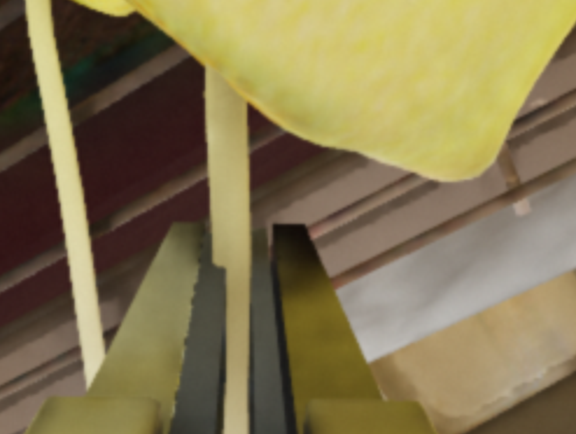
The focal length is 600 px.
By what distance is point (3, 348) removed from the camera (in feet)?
0.474

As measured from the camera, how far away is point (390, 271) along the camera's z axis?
0.538 feet

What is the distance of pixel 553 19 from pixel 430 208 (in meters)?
0.093

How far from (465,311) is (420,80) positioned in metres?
0.165

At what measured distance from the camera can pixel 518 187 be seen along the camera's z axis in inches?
5.08

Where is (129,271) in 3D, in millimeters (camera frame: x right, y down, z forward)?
(-39, 14, 143)

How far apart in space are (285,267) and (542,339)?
0.357 metres

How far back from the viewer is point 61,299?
0.150 m

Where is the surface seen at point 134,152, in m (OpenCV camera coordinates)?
(-0.076, -0.030, 0.298)

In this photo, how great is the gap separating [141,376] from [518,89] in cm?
3.9

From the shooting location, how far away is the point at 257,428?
3.7 centimetres

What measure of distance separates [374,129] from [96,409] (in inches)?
1.30

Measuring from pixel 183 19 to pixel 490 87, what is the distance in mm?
25

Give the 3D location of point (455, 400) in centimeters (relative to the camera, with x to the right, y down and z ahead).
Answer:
(10.8, 11.9, 38.5)

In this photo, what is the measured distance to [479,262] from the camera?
0.178 metres

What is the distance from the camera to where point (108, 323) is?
0.475ft

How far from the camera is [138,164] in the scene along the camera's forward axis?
0.983ft

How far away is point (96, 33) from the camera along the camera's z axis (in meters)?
0.282
